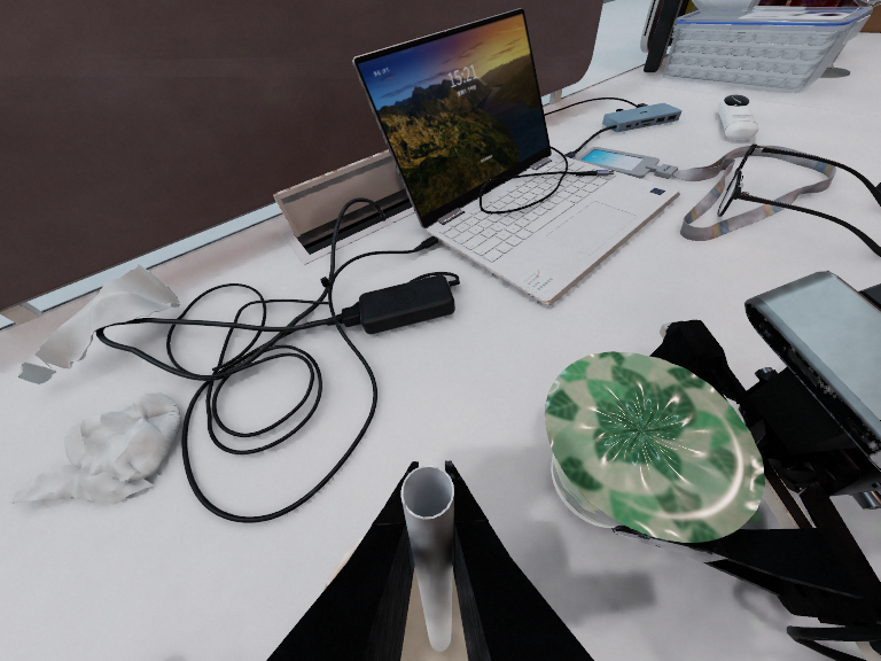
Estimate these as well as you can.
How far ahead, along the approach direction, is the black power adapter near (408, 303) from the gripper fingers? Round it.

9 in

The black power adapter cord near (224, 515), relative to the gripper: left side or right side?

left

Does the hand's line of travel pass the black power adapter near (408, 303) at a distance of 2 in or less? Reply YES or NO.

YES

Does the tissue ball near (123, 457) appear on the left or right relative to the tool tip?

left

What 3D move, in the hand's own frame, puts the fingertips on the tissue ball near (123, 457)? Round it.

left 10 in / down 4 in / forward 5 in

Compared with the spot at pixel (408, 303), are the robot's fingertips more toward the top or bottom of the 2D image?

bottom

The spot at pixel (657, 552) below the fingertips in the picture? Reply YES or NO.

YES

